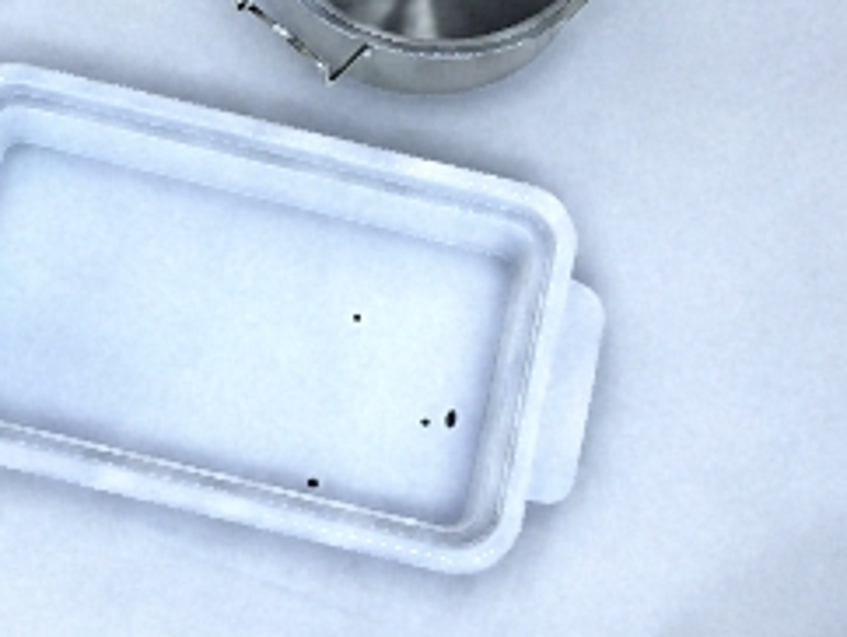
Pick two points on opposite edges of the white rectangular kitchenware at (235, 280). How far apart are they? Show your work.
Real size ≈ 10.0 cm
Edge pixels: (181, 507), (273, 122)
Size in the image = √((273 - 181)² + (507 - 122)²) = 396 px
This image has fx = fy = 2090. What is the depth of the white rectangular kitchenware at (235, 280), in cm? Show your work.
Distance = focal length · real size / size in the image = 2090 · 10.0 / 396 = 52.8 cm
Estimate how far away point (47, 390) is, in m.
0.51
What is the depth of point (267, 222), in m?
0.54
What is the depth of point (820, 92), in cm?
56.3
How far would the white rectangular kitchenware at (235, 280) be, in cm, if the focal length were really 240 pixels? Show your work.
Distance = focal length · real size / size in the image = 240 · 10.0 / 396 = 6.1 cm
